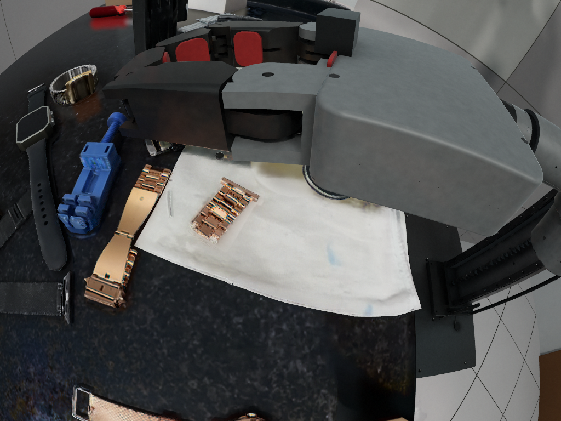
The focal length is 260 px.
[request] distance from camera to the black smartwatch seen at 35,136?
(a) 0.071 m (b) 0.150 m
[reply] (b)
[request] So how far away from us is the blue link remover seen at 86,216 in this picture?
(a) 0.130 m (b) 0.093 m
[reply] (a)
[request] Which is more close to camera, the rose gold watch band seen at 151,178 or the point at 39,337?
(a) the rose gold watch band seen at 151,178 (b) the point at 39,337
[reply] (b)
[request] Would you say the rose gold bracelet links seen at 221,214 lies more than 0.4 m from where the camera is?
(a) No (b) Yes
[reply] (a)
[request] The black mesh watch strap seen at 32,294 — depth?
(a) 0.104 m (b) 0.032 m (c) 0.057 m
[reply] (a)
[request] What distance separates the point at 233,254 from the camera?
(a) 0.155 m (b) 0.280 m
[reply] (a)
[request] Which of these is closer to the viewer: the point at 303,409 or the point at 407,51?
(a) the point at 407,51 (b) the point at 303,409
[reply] (b)
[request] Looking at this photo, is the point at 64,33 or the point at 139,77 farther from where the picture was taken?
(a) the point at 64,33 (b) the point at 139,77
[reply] (a)
